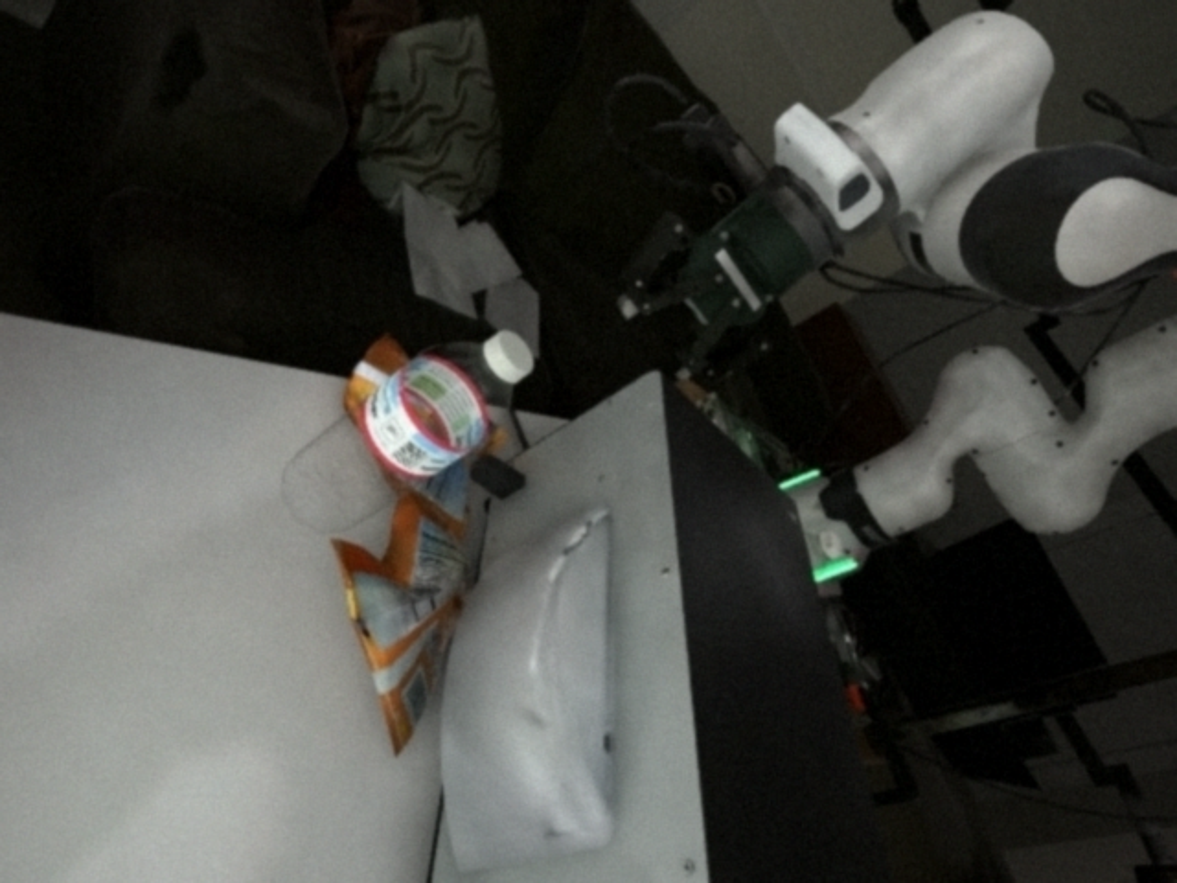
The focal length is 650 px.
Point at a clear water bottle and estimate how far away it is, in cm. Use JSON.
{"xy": [372, 471], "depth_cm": 38.1}
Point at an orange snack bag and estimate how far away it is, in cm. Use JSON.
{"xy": [409, 652], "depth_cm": 38.5}
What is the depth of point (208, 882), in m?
0.30
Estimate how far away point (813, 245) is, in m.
0.46
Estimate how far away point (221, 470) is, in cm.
40.3
